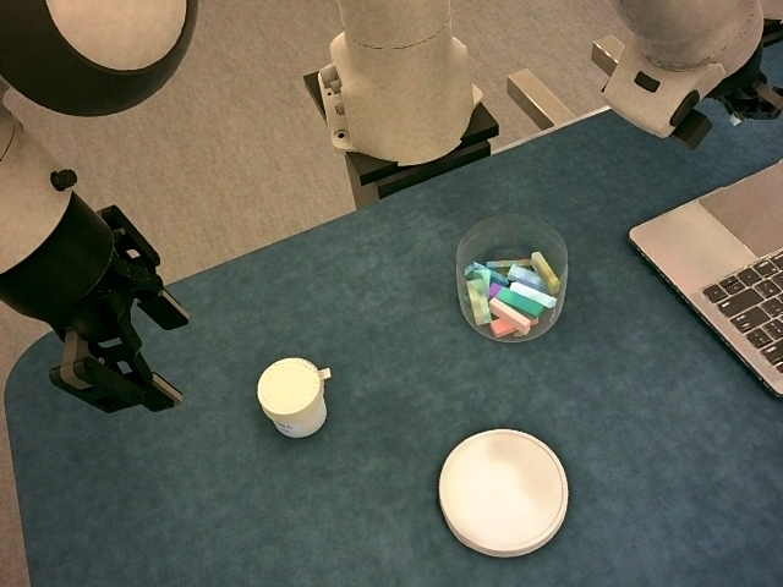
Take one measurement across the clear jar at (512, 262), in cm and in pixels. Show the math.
Actual size ≈ 11.7 cm
Edges: (512, 214), (512, 342)
Size in the image = 342 − 214 = 128 px
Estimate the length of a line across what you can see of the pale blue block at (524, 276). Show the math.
Actual size ≈ 3.5 cm
Edges: (509, 271), (544, 284)
Size in the image = √((544 − 509)² + (284 − 271)²) = 37 px
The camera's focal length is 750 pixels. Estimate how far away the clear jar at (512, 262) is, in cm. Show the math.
Distance from the camera = focal length × actual size / size in the image = 750 × 11.7 / 128 = 68.6 cm
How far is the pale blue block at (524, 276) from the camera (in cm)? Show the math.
Distance from the camera = focal length × actual size / size in the image = 750 × 3.5 / 37 = 70.9 cm
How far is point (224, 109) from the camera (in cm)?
214.4
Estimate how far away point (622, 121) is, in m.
0.850
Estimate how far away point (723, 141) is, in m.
0.813
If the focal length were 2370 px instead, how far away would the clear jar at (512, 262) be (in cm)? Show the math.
Distance from the camera = focal length × actual size / size in the image = 2370 × 11.7 / 128 = 216.6 cm
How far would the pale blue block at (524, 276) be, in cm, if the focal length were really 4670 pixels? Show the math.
Distance from the camera = focal length × actual size / size in the image = 4670 × 3.5 / 37 = 441.8 cm
